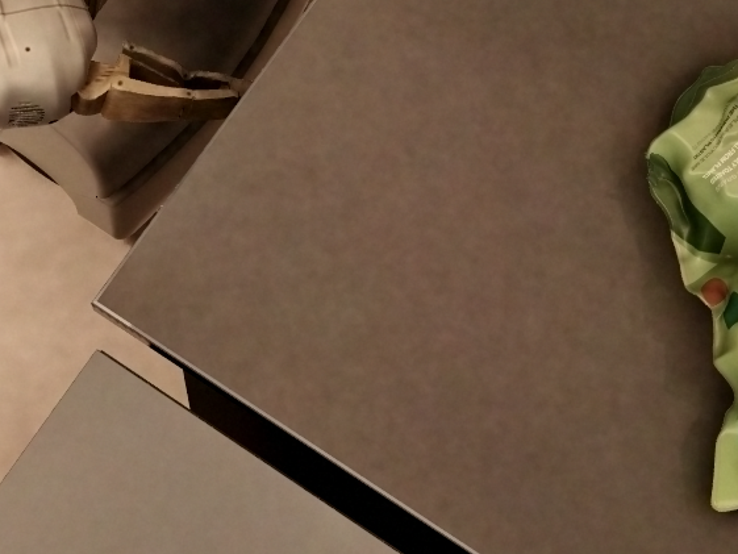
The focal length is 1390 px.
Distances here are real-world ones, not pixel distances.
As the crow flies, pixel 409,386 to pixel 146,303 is 5.0 inches.
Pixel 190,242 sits 25.5 inches from the camera.
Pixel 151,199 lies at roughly 57.6 inches from the camera.
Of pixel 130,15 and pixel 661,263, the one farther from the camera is pixel 130,15.
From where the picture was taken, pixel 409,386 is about 25.3 inches away.
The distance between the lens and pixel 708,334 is 26.1 inches.
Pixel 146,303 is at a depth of 25.1 inches.
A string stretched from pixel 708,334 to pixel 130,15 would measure 28.9 inches.
